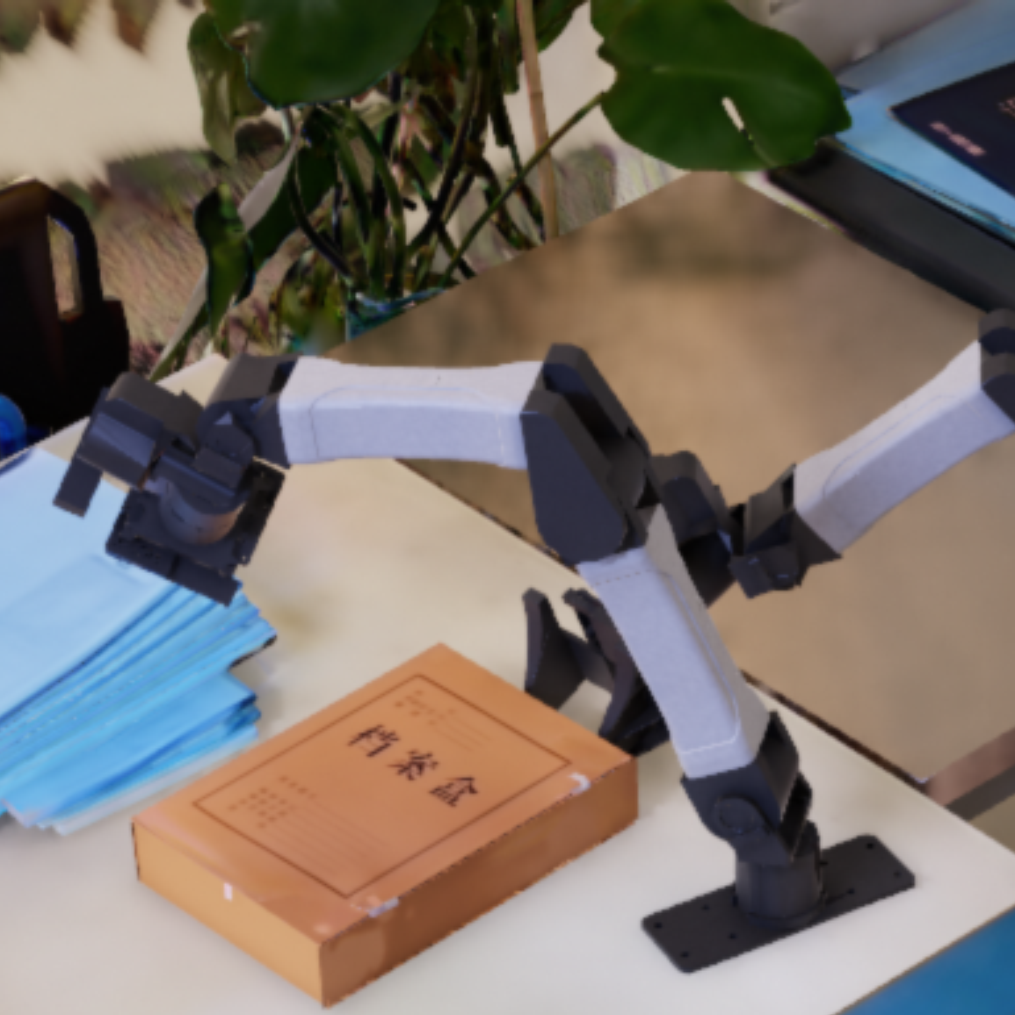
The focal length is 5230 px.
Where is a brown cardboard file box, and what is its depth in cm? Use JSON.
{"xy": [272, 810], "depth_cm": 386.7}
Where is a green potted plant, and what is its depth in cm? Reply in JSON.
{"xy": [786, 96], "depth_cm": 456.2}
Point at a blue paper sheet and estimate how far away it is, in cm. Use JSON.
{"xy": [83, 742], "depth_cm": 399.6}
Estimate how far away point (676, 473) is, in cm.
393.0
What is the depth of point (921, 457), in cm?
389.5
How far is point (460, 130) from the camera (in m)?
4.64
